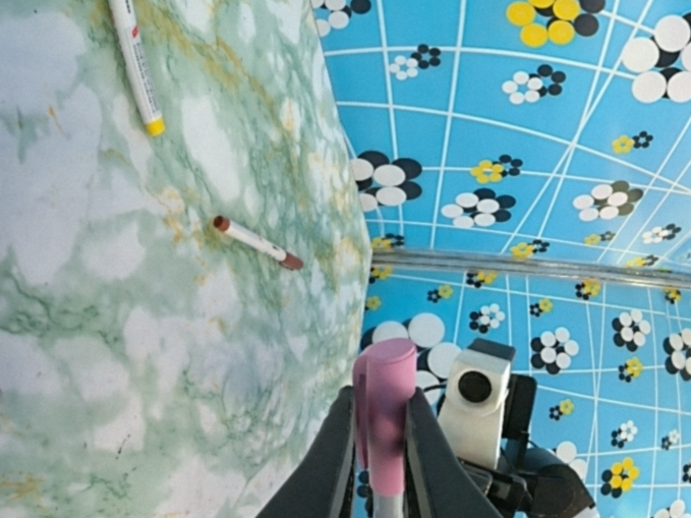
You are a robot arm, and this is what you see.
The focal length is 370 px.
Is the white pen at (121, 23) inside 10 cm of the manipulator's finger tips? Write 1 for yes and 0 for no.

0

